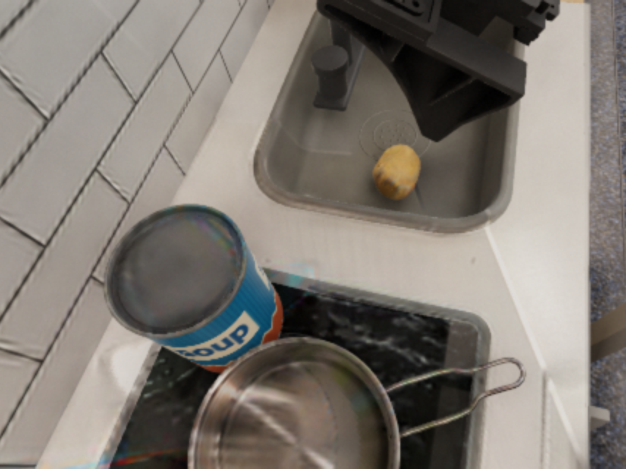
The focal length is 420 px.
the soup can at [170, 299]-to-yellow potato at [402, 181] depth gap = 14.7cm
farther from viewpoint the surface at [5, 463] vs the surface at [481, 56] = the surface at [5, 463]
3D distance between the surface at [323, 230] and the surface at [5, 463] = 21.2cm
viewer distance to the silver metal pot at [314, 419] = 22.7cm
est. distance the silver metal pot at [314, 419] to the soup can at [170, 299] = 10.4cm
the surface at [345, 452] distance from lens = 21.7cm
